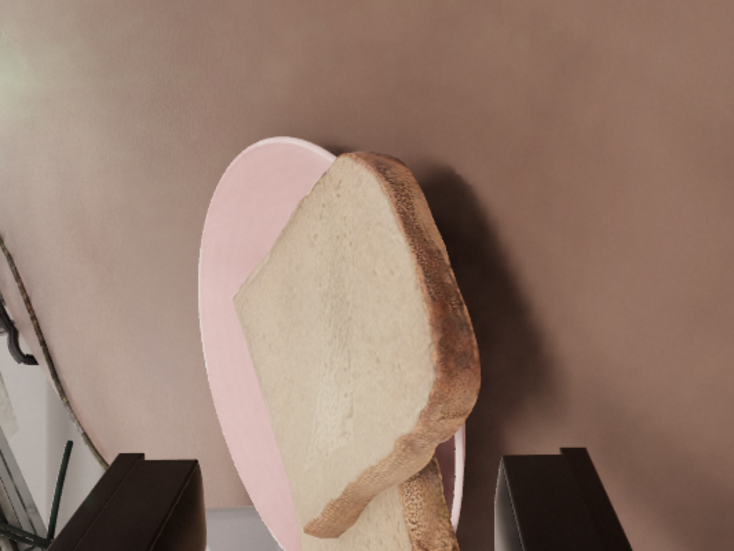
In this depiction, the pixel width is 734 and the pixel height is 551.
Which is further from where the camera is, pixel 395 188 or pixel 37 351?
pixel 37 351

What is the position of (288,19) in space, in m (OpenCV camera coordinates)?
(-0.034, -0.112, 0.400)

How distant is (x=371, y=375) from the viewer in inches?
12.03

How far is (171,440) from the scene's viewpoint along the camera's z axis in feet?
2.022

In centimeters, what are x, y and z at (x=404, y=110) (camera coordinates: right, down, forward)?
(1.4, -6.2, 34.4)

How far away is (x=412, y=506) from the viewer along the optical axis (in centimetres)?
31.9

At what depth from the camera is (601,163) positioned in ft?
0.889

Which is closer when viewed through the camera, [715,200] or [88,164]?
[715,200]

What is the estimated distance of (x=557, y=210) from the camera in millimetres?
289

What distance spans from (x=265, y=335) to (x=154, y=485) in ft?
0.739

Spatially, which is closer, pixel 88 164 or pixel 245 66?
pixel 245 66

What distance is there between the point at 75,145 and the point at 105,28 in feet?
0.394

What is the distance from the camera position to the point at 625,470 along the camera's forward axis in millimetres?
285

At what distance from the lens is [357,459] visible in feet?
1.046

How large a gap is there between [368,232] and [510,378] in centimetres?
7.5

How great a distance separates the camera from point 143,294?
1.998 ft

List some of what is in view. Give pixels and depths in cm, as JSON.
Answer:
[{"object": "bread slice", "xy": [331, 390], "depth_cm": 33.2}]
